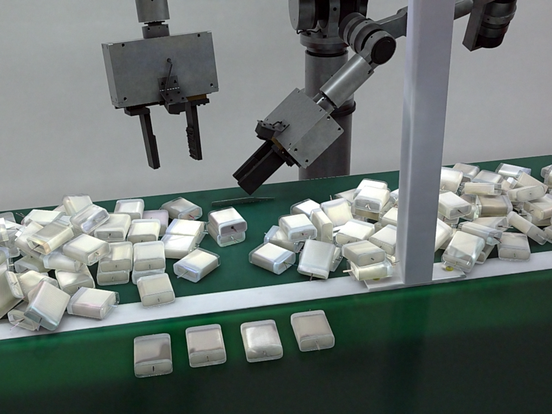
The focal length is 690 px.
Before the grasp: does the rounded rectangular block @ [147, 355] fit within a 0.079 m grip aperture?
Yes
What would the white rounded block @ [309, 265] measure tip to tip?
0.061 m
Please work out how wide the white rounded block @ [309, 265] is.
0.042 m
